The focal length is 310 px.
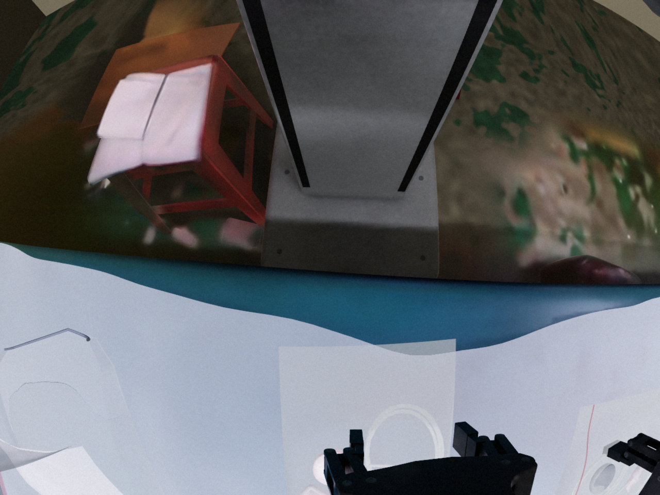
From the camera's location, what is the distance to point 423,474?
0.10 meters

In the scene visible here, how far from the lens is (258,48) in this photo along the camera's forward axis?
0.26m

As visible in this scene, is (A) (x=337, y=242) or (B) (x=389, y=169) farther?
(A) (x=337, y=242)

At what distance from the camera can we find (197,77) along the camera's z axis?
0.60m

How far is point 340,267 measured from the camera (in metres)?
0.65

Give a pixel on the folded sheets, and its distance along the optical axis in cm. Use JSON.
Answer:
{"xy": [138, 130], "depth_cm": 57.8}

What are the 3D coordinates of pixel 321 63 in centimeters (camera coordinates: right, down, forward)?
(-0.9, -18.7, 27.9)

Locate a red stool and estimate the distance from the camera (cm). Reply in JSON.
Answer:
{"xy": [210, 170], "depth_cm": 65.4}

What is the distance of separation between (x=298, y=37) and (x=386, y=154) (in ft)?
0.86

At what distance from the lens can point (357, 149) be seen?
46.0 centimetres

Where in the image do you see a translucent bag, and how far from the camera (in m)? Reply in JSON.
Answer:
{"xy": [70, 465], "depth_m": 0.119}

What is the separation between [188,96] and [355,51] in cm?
49.8

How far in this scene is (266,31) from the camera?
0.23 metres

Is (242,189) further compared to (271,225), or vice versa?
(242,189)

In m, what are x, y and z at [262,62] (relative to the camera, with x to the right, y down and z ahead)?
(-0.070, -0.191, 0.277)

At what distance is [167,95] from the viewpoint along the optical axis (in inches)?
23.45

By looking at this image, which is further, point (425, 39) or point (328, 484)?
point (425, 39)

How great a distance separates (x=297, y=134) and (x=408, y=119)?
0.519ft

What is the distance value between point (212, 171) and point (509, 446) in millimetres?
705

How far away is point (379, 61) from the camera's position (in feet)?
0.88
